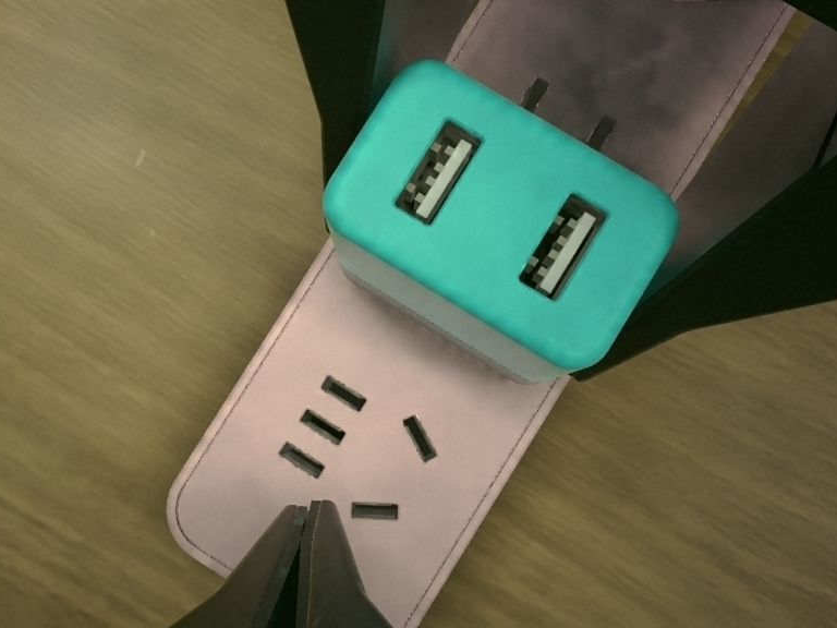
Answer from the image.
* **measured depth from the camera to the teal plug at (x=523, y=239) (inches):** 5.0
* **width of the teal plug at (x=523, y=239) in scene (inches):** 1.5
